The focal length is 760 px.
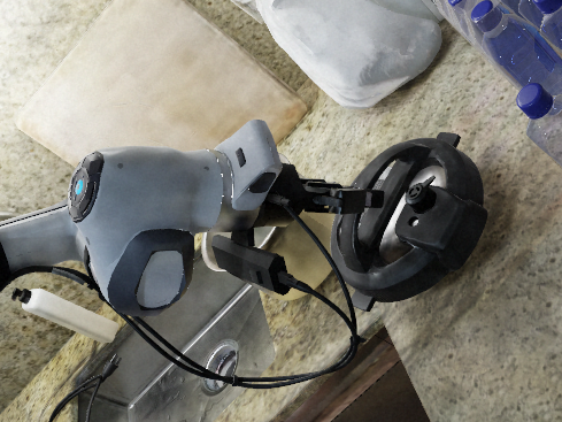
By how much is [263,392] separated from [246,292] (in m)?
0.45

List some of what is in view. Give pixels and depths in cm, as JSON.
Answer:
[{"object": "black power cord", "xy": [112, 365], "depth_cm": 152.4}, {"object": "white bag", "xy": [335, 33], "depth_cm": 115.6}]

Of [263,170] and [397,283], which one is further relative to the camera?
[397,283]

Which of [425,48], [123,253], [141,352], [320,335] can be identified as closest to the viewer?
[123,253]

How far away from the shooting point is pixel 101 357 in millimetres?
1581

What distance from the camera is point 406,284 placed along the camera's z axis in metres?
0.89

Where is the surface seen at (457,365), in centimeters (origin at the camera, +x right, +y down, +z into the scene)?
(20.8, 18.1, 87.4)

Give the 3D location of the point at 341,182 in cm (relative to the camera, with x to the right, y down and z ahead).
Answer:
(10.0, -4.7, 122.7)

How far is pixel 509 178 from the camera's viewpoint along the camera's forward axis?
950 mm

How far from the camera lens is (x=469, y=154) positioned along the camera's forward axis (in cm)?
102.9

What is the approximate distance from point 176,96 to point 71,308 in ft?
1.54

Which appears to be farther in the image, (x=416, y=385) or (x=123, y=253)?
(x=416, y=385)

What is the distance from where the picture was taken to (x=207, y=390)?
1.52 metres

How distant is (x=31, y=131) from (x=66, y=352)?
538 mm

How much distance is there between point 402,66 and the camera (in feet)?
3.85

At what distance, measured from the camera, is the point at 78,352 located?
1650mm

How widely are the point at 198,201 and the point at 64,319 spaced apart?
2.733ft

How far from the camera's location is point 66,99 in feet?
4.49
